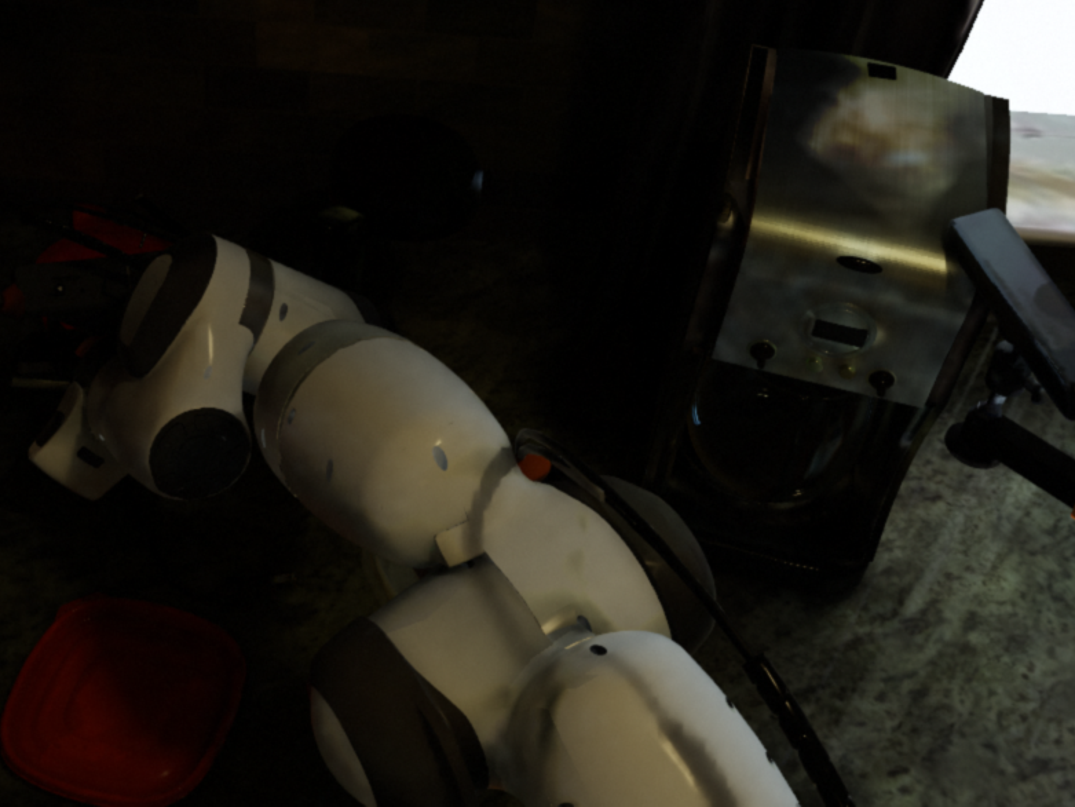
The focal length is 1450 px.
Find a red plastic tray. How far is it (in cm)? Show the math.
Position in the image: (103, 672)
Endpoints: (22, 667), (224, 740)
Size in pixels = sqrt((224 - 22)^2 + (740 - 667)^2) = 215 px
Physical size: about 15.8 cm
Depth = focal length * physical size / size in pixels = 1450 * 15.8 / 215 = 106.6 cm
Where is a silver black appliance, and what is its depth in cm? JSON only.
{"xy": [781, 283], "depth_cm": 98.6}
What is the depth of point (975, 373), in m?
1.39
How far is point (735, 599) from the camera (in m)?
1.17
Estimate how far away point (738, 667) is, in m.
1.13
